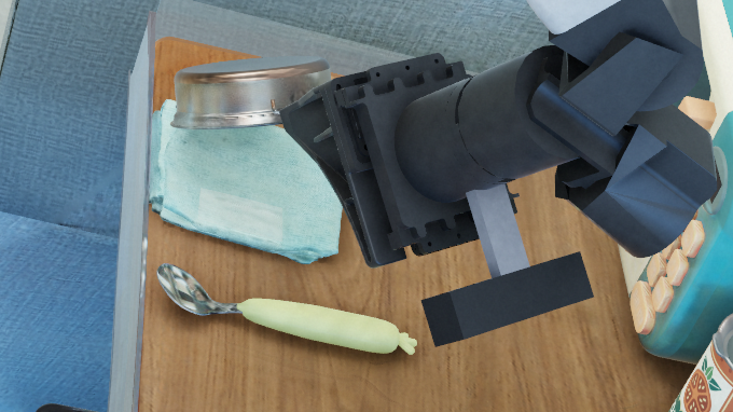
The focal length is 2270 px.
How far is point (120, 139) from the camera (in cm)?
152.5
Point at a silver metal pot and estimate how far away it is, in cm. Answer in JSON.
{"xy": [227, 85], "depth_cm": 126.2}
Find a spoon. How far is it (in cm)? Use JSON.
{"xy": [360, 338], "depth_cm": 124.7}
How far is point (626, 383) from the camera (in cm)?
131.0
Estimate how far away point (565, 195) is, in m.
1.14
